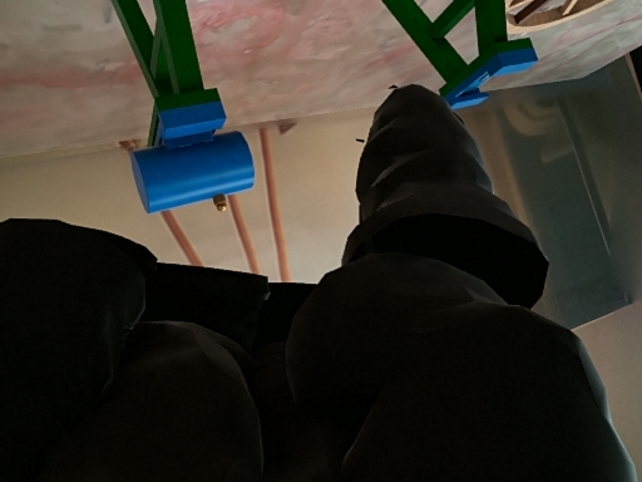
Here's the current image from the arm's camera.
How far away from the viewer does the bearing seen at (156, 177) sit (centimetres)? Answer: The bearing seen at (156, 177) sits about 21.9 centimetres away.
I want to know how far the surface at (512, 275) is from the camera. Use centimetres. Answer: It's roughly 7.7 centimetres from the lens.
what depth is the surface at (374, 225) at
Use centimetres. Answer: That's 6.5 centimetres.
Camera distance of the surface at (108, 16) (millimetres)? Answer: About 355 millimetres from the camera.
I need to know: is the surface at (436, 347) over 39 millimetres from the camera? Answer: yes
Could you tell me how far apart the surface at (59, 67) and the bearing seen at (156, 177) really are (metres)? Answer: Around 0.233 metres, point to point.
